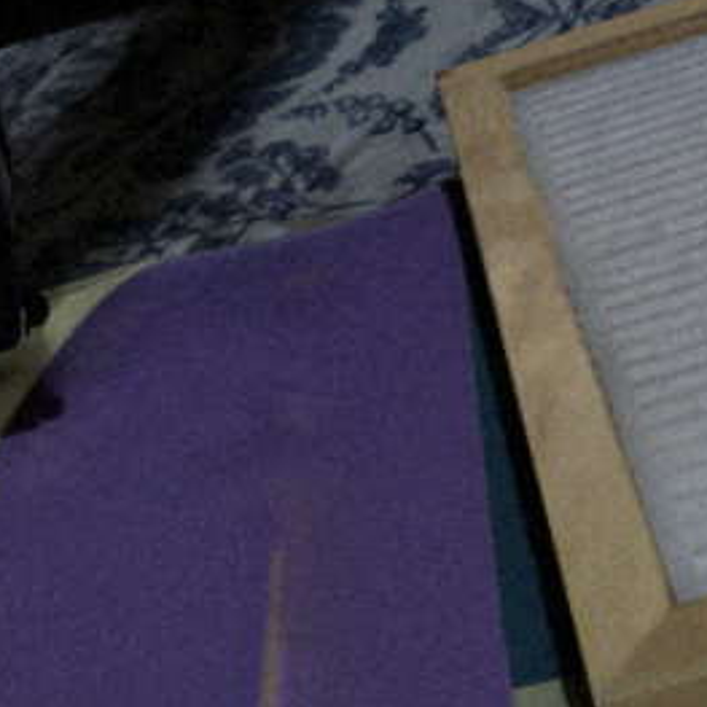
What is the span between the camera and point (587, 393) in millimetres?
306

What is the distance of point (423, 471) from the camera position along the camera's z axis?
333 mm

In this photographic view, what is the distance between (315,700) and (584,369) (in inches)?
2.98

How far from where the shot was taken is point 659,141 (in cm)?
38.5

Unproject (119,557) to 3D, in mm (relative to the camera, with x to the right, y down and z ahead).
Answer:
(-42, 37, 324)

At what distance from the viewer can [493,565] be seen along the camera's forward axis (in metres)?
0.303

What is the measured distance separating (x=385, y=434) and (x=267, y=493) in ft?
0.093

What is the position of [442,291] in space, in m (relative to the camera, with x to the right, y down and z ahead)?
(0.019, -0.014, 0.386)

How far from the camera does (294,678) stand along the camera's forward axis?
29.0 centimetres

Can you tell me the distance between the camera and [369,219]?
43.6 centimetres

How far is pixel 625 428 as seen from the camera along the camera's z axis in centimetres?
30.2

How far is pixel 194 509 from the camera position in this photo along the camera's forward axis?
1.091 feet

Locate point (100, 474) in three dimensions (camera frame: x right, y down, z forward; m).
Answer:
(-0.049, 0.024, 0.347)

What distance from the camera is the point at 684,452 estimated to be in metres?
0.292
